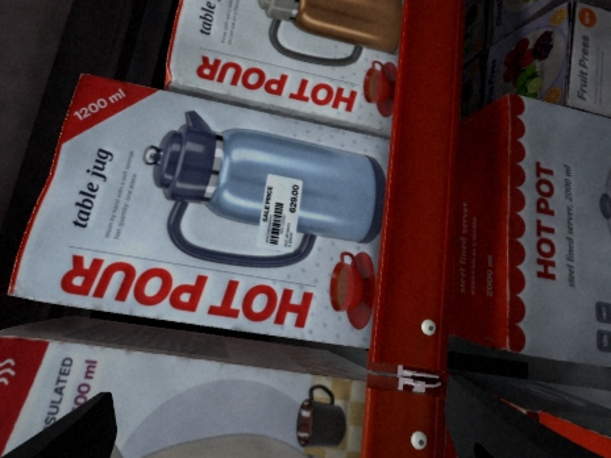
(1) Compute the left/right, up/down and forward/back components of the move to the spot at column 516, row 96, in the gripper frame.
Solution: It's 20.8 centimetres right, 7.7 centimetres up and 25.4 centimetres forward in the gripper's frame.
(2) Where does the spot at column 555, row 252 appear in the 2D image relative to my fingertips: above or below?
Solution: In the 2D image, the spot at column 555, row 252 is above the fingertips.
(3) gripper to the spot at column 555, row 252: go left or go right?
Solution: Pretty sure it's right.
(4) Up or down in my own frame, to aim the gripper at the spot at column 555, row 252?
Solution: Go down.
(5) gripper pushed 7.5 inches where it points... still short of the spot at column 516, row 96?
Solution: Yep
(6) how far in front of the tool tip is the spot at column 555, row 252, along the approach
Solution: Approximately 19.8 centimetres.
